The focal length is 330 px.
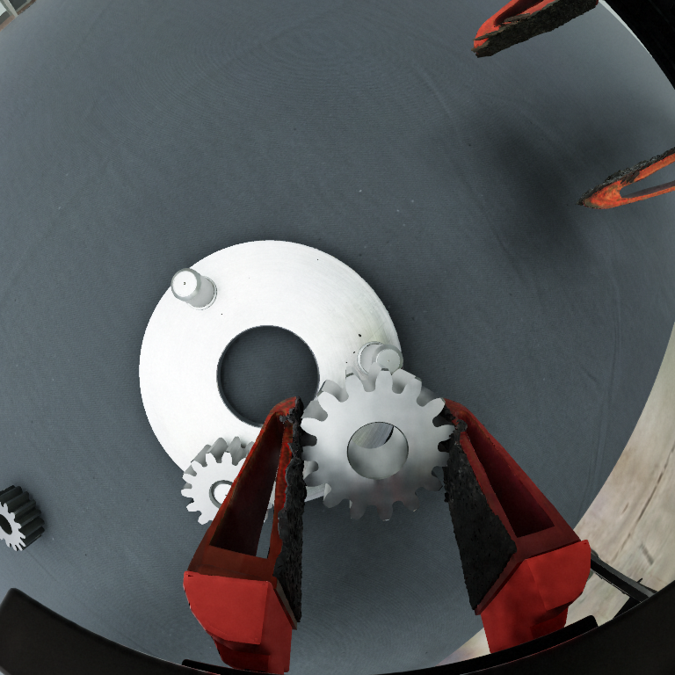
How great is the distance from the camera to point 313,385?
0.549 feet

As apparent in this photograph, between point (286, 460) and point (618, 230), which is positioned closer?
point (286, 460)

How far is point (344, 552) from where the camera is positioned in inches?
6.56

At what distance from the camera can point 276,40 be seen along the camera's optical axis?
170 millimetres

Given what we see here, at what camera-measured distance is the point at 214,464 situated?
0.126 meters

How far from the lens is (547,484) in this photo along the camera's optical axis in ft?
0.612

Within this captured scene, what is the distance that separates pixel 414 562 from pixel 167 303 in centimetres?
21.1

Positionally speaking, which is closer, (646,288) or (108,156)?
(108,156)

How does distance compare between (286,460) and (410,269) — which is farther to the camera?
(410,269)

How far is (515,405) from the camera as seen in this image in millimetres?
183

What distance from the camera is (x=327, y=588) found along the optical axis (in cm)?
16.4

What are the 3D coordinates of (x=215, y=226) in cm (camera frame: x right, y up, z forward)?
(-6.6, 6.0, 16.3)

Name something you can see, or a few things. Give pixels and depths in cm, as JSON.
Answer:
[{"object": "metal gear", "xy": [400, 466], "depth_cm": 8.0}]

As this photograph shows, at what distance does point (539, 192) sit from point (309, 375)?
20.5 centimetres

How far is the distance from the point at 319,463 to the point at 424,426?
2.8cm

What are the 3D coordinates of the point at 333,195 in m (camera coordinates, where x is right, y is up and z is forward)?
(-0.002, 0.079, 0.171)

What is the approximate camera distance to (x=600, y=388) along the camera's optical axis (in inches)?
7.69

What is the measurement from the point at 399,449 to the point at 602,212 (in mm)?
275
